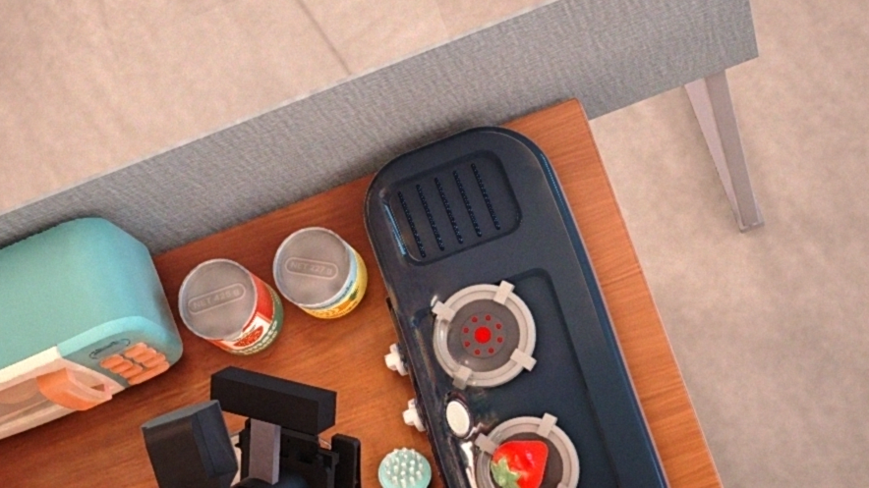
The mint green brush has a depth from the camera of 5.2 feet.
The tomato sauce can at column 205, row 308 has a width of 0.2 feet.
